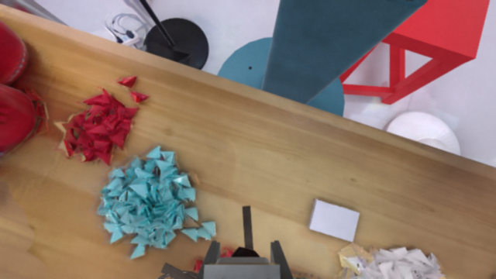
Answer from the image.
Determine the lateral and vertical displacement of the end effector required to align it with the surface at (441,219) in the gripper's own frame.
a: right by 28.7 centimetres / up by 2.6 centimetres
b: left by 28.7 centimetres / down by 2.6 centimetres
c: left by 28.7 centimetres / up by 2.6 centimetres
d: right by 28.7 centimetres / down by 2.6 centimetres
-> d
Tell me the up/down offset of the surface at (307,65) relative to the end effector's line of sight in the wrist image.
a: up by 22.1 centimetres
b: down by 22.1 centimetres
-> a
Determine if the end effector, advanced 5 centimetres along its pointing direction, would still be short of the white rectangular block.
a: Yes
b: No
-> a
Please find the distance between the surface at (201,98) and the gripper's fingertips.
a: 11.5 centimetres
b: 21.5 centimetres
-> b
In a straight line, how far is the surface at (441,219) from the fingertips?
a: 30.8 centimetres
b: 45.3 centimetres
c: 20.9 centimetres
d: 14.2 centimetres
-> a
